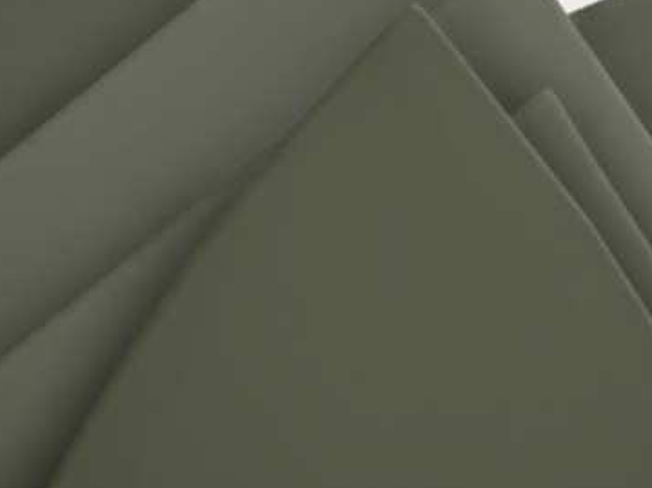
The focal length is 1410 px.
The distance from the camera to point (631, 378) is twelve centimetres.
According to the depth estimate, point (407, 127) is thirteen centimetres from the camera.
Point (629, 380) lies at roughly twelve centimetres from the camera.
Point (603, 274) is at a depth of twelve centimetres.
